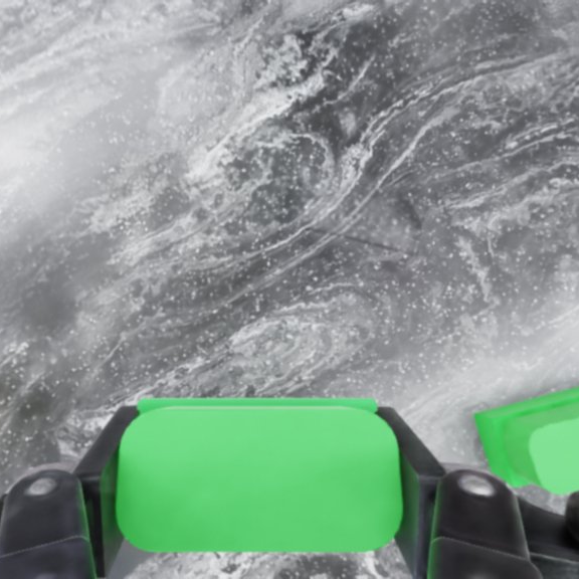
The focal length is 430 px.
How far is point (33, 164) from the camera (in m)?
0.242
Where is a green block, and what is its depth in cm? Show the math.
Position in the image: (222, 448)
Endpoints: (117, 474), (400, 474)
Span in the image = 400 - 117 = 283 px
Real span ≈ 5.9 cm
Depth = focal length * real span / span in the image = 430 * 5.9 / 283 = 9.0 cm
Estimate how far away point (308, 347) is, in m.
0.224
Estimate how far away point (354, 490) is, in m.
0.088
